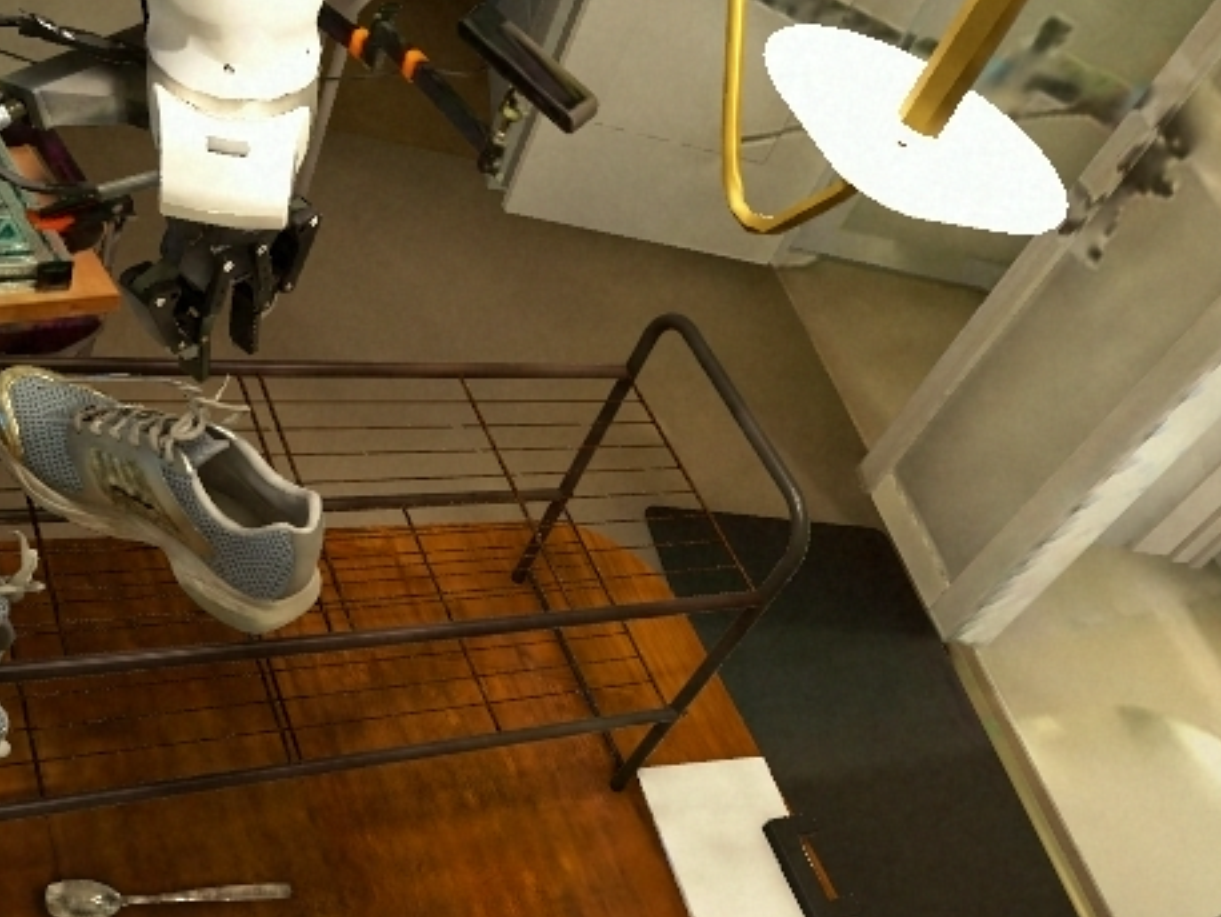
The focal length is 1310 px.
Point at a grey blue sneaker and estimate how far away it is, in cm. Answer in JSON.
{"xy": [102, 483], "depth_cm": 88.3}
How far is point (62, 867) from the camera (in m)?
1.099
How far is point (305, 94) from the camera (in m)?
0.676
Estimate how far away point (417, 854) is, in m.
1.232
